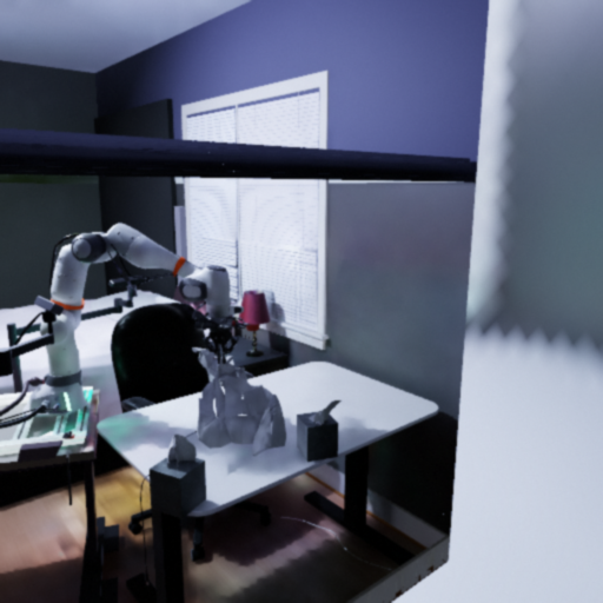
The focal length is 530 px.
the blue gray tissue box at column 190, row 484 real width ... 0.15 m
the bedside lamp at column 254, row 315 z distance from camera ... 2.98 m
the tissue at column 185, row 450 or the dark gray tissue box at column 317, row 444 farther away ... the dark gray tissue box
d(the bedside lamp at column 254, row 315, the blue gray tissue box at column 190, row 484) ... 1.58 m
